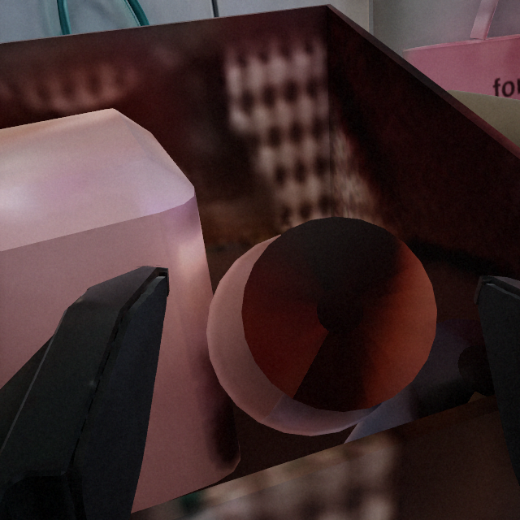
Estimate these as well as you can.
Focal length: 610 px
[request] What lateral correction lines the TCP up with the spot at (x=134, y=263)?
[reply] Something like 50 millimeters to the left.
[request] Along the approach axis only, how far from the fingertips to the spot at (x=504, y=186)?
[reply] Close to 74 millimeters.
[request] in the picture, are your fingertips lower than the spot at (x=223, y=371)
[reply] No.
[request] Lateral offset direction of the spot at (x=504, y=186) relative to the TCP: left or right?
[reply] Going by the photo, right.
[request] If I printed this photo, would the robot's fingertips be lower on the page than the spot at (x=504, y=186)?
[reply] Yes.
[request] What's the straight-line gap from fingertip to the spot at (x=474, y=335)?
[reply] My estimate: 45 millimeters.
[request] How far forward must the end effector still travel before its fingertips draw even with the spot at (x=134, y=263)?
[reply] I'd say 54 millimeters.
